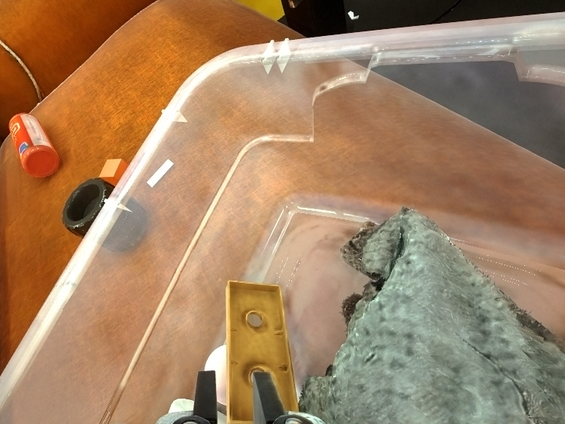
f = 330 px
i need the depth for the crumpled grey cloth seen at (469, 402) 17.4 centimetres
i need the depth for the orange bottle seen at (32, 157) 40.5 centimetres
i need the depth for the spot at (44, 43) 54.7 centimetres
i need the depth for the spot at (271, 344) 22.7 centimetres
